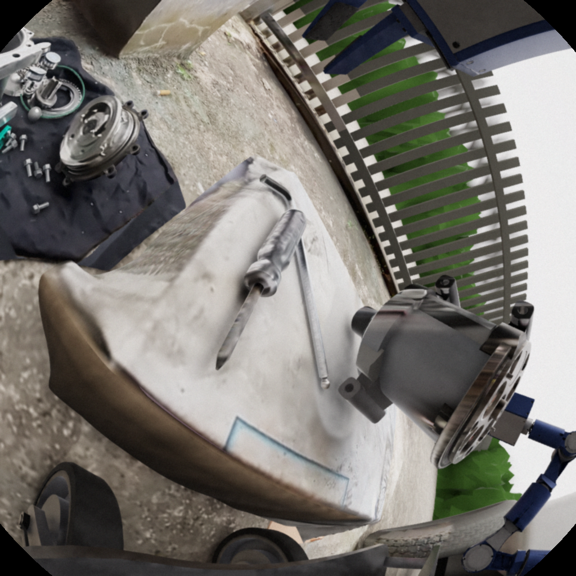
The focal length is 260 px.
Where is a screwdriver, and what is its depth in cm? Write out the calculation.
Position in the image: (278, 261)
Edges: (244, 283), (270, 296)
Apparent span = sqrt((270 - 244)^2 + (296 - 283)^2) = 29 px
Physical span: about 2.0 cm
Depth = focal length * physical span / apparent span = 260 * 2.0 / 29 = 17.9 cm
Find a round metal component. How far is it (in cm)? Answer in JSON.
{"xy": [75, 91], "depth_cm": 23.7}
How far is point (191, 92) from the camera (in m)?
0.52
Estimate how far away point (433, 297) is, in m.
0.21
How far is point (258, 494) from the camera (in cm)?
16.8
